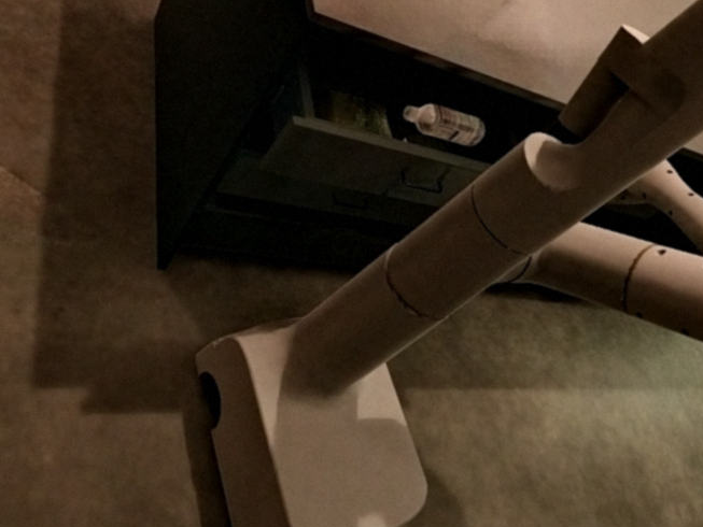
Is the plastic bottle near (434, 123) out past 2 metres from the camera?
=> nope
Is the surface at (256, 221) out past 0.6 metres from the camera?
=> yep
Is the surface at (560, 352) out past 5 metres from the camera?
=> nope
